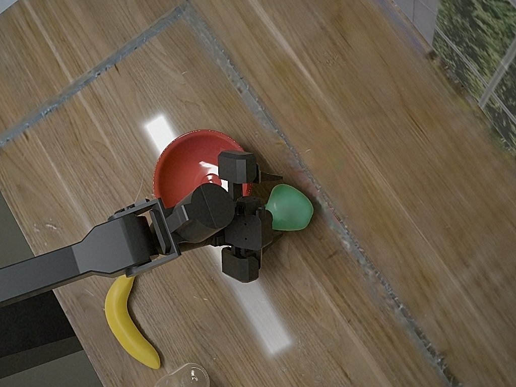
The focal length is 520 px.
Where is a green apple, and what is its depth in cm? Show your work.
Position in the image: (285, 202)
Edge pixels: (268, 200), (309, 222)
Size in pixels = sqrt((309 - 268)^2 + (222 - 200)^2) = 47 px
True size: about 7.0 cm
Depth = focal length * true size / size in pixels = 520 * 7.0 / 47 = 77.4 cm
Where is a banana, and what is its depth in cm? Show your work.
Position in the image: (119, 327)
Edge pixels: (115, 279), (139, 361)
Size in pixels = sqrt((139 - 115)^2 + (361 - 279)^2) = 85 px
True size: about 13.4 cm
Depth = focal length * true size / size in pixels = 520 * 13.4 / 85 = 82.0 cm
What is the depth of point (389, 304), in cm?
77.8
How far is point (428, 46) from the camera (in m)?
0.807
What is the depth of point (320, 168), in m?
0.821
